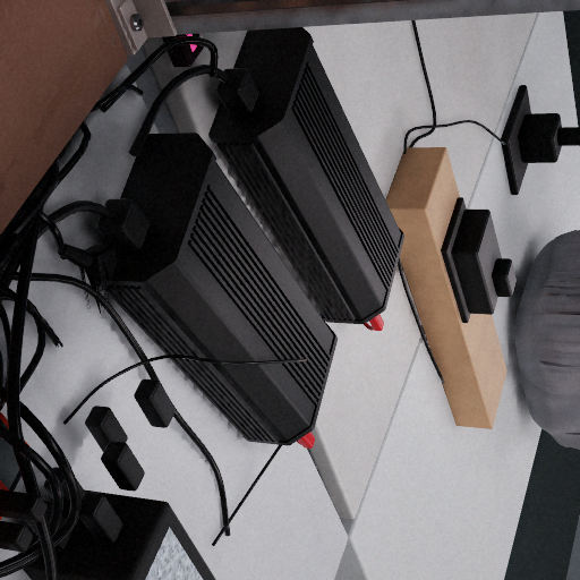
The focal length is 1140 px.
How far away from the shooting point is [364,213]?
1041 mm

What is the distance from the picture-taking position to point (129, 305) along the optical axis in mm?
783

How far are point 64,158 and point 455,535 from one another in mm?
1008

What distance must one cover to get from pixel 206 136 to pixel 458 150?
26.44 inches

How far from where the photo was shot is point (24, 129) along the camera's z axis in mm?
684

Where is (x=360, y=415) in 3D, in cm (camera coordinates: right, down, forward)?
(7.6, 13.5, 122.6)

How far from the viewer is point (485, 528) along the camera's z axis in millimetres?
1708

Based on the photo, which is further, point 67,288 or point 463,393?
point 463,393

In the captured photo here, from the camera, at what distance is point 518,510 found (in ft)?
6.205

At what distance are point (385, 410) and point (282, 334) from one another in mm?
430

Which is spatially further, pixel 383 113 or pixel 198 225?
pixel 383 113

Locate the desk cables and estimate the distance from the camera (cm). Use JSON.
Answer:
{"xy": [101, 254], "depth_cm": 74.5}

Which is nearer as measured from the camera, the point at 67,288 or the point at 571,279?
the point at 67,288

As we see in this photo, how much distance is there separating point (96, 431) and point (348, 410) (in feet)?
1.655

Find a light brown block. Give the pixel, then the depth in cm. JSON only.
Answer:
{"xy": [476, 346], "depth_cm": 143.5}

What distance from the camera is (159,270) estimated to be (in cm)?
74.5

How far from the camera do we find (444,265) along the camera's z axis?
130.2cm

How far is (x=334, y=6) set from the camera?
722 mm

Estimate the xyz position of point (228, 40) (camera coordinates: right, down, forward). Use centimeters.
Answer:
(-5.0, -20.3, 92.4)
